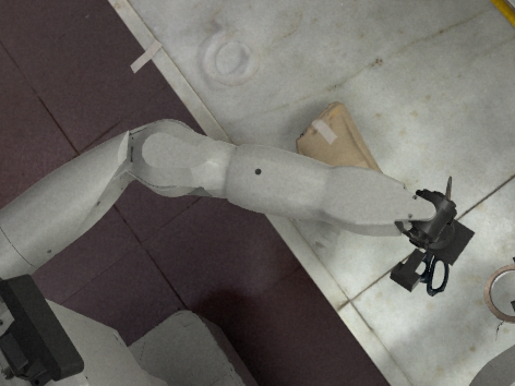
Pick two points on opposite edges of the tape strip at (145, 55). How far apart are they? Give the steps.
True size ≈ 7.3 cm
Edge pixels: (132, 69), (159, 42)
Apparent size = √((159 − 132)² + (69 − 42)²) = 38 px
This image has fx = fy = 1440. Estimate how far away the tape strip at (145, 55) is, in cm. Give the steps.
Distance = focal length × true size / apparent size = 1440 × 7.3 / 38 = 276.6 cm
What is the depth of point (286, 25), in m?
2.694
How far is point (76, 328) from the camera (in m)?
2.338
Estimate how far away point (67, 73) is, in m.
3.796
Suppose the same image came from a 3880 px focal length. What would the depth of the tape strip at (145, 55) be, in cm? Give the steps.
Distance = focal length × true size / apparent size = 3880 × 7.3 / 38 = 745.4 cm
